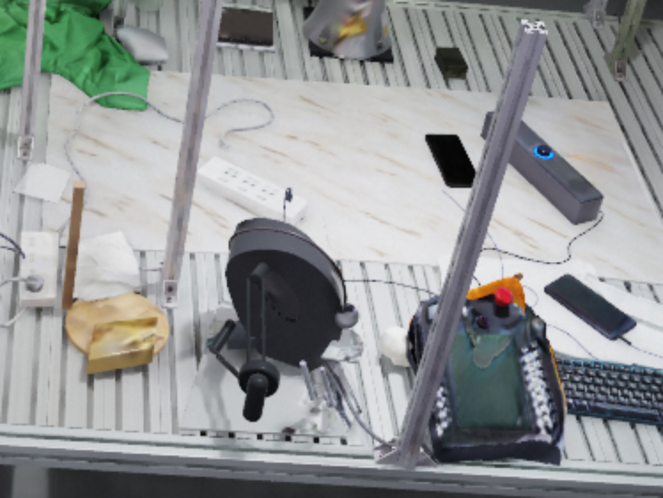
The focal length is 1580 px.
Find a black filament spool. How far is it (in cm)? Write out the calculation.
Location: (257, 351)
Edges: (264, 433), (315, 243)
Size in pixels = √((315 - 264)² + (433 - 243)²) = 197 px
Actual size ≈ 31.1 cm
Depth = focal length · actual size / size in pixels = 1580 · 31.1 / 197 = 249.4 cm
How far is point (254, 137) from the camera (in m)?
3.177
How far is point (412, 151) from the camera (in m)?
3.199
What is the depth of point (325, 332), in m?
2.576
